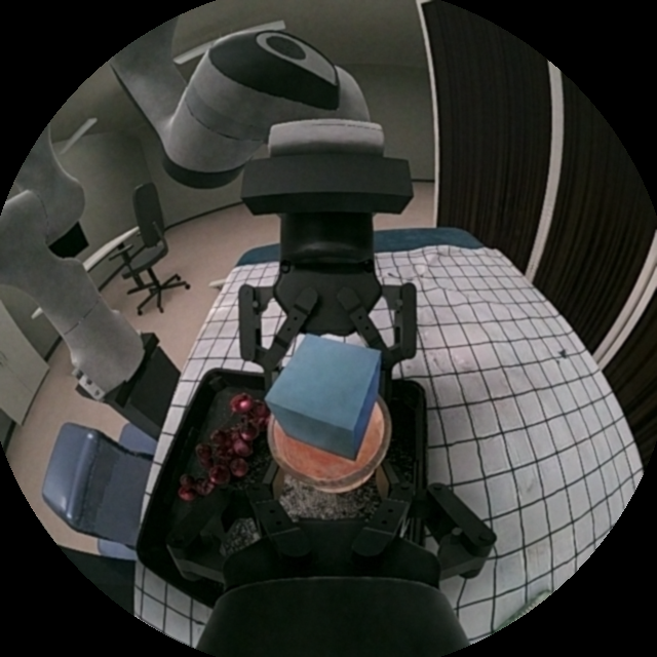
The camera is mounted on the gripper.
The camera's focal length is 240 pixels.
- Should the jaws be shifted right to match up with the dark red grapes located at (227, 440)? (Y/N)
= N
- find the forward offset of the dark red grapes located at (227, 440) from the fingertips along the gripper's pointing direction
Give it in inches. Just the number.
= 2.8
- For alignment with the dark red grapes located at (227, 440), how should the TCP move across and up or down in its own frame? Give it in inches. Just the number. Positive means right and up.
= -4.3, -0.4
